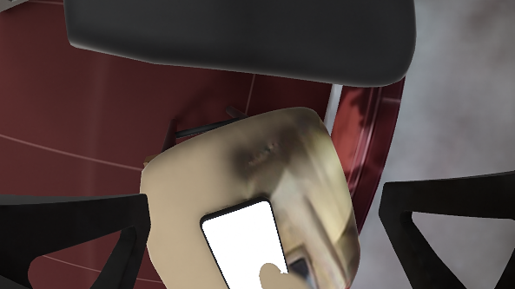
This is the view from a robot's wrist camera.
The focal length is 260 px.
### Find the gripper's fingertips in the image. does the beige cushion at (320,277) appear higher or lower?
Lower

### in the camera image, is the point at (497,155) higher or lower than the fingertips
Higher

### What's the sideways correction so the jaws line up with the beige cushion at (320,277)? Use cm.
Right by 9.7 cm

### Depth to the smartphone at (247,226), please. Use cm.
24.7 cm

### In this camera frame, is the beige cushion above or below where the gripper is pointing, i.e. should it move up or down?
Down

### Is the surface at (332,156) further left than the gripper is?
No

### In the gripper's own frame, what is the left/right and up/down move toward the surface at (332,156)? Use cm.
Right by 9.3 cm, then down by 3.6 cm

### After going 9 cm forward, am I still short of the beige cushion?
Yes

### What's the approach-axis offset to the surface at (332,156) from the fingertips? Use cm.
18.1 cm

